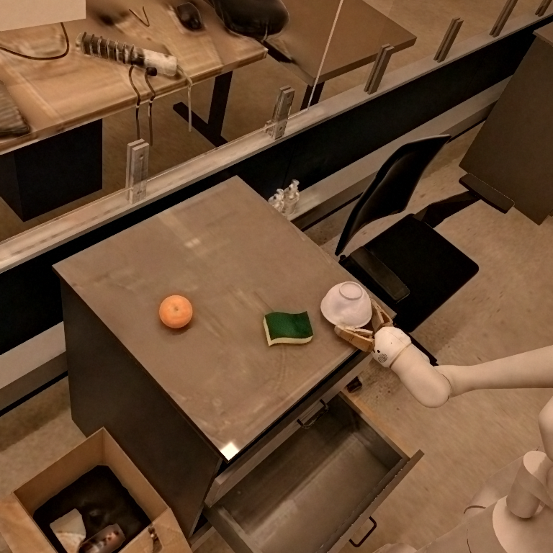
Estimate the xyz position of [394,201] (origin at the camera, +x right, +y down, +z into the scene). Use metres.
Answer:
(0.466, -0.293, 2.327)

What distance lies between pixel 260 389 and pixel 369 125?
1532mm

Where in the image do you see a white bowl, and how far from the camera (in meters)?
[344, 311], 1.412 meters

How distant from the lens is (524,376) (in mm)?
1240

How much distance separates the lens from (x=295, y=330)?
4.622ft

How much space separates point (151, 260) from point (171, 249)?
62 millimetres

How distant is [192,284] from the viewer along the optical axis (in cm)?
146.0

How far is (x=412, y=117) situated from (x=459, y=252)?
816mm

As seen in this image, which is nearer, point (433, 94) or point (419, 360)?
point (419, 360)

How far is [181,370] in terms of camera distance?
4.282 feet

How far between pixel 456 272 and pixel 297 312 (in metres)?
1.01

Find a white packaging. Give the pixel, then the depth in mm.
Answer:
[67,528], 1599 mm

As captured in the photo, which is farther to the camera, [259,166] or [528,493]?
[259,166]

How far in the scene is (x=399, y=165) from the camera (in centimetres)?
208.4

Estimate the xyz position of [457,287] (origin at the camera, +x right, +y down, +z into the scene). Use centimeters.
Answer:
(68.0, 4.2, 221.9)

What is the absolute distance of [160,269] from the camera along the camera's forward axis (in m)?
1.47

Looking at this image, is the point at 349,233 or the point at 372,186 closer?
the point at 372,186

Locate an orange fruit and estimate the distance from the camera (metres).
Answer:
(170, 314), 1.319 metres

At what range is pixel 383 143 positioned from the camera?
9.048ft

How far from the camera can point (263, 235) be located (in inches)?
63.70
